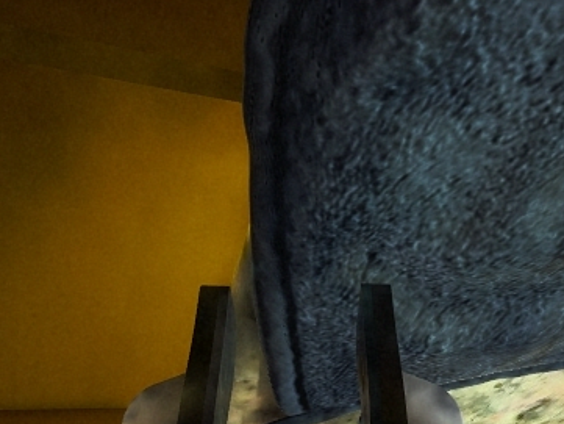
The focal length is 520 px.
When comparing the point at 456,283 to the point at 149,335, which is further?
the point at 149,335

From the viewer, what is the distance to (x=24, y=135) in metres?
0.301

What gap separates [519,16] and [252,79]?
0.058 metres

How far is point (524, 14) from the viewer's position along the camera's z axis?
0.341 feet

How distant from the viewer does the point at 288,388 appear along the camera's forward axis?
190 mm

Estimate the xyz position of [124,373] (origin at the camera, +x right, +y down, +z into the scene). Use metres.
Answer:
(-0.141, 0.144, 0.474)

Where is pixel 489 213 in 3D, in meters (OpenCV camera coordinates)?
(0.058, 0.000, 0.142)

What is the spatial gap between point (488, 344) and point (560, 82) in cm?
10.2

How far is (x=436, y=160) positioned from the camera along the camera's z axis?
127 mm

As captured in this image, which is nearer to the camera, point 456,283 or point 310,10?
point 310,10

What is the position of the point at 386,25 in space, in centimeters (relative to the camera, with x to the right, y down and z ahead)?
(2.0, -3.6, 10.0)

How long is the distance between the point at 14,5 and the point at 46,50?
0.021m

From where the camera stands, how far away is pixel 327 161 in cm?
12.0

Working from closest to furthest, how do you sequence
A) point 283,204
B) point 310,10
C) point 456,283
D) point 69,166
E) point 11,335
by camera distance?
1. point 310,10
2. point 283,204
3. point 456,283
4. point 69,166
5. point 11,335

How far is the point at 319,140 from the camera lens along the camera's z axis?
0.117 metres

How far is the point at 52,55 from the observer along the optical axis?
0.186m

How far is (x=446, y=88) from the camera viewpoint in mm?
114

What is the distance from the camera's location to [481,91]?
0.383 feet

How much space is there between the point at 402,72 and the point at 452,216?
2.11 inches

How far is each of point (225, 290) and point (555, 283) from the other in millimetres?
115

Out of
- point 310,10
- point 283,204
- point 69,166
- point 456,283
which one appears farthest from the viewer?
point 69,166

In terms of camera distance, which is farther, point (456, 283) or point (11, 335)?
point (11, 335)

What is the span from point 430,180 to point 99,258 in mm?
297
